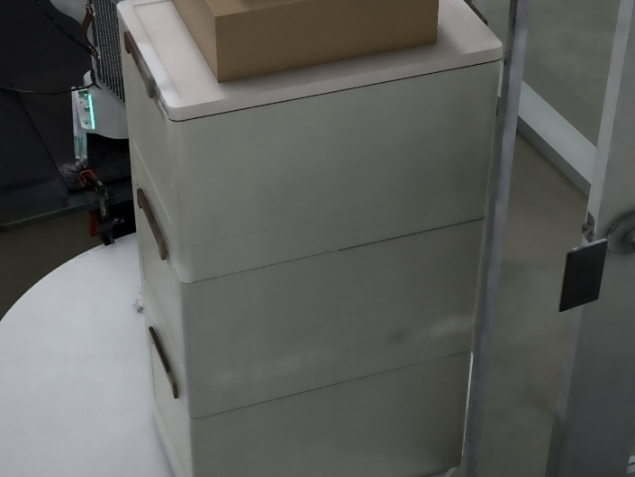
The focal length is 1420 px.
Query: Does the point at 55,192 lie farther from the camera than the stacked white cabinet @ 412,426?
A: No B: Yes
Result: B: Yes
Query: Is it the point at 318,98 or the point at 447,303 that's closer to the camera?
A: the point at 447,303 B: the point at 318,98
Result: B: the point at 318,98
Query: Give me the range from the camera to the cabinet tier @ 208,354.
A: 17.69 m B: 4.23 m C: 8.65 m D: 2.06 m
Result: D: 2.06 m
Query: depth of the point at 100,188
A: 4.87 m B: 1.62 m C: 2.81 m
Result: C: 2.81 m
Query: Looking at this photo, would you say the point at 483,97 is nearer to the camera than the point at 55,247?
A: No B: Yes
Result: B: Yes
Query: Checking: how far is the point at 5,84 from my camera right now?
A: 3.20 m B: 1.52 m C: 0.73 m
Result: A: 3.20 m
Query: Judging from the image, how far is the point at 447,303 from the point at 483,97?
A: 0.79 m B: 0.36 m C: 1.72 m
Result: B: 0.36 m
